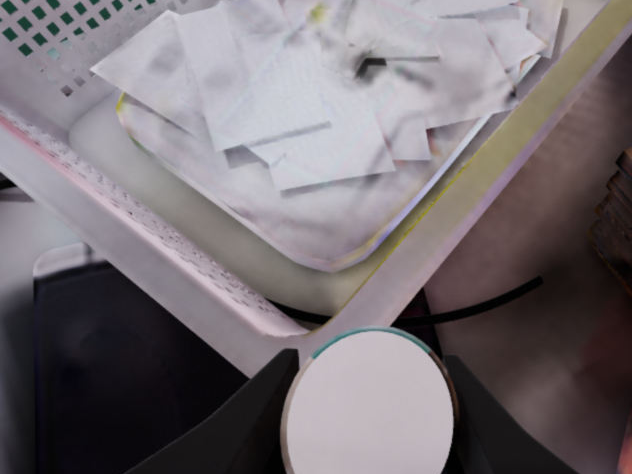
Prompt: Left/right offset of the white scrap basket at (x=82, y=187) with respect to the end effector? Roughly is fine. Tell me briefly.
Response: Probably 13 cm left.

Prompt: Give the along-axis distance from the fingertip plane to the white scrap basket at (x=82, y=187). Roughly is fine. Tell me briefly.
Response: It's 13 cm.

